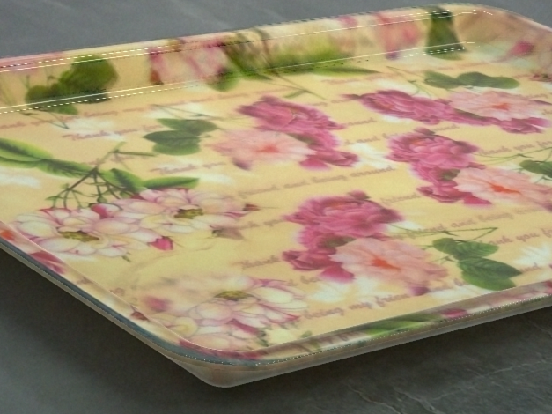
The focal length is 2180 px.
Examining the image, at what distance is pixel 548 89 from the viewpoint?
0.774m

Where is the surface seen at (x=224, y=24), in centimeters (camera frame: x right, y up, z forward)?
(-1.9, 6.9, 82.2)

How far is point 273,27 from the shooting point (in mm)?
763

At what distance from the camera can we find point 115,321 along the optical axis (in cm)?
51.9

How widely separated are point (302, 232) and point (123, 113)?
0.103 metres

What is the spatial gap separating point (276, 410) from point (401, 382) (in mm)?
39

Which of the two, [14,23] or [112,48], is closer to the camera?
[112,48]

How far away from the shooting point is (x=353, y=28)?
782 millimetres

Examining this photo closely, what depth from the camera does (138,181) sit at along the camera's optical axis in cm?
64.1

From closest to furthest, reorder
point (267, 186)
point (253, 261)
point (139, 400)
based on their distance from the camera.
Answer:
1. point (139, 400)
2. point (253, 261)
3. point (267, 186)

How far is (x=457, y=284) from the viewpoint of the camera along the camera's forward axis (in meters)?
0.595

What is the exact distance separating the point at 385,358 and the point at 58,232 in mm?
101

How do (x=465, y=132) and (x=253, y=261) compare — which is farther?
(x=465, y=132)

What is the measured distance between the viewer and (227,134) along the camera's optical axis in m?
0.689

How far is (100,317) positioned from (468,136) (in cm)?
19.5

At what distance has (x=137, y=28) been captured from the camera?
80.4 centimetres

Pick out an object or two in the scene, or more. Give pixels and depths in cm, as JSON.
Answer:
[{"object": "floral tray", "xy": [239, 224], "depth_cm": 61.8}]

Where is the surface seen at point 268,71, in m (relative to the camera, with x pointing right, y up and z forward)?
(-0.002, 0.047, 0.751)
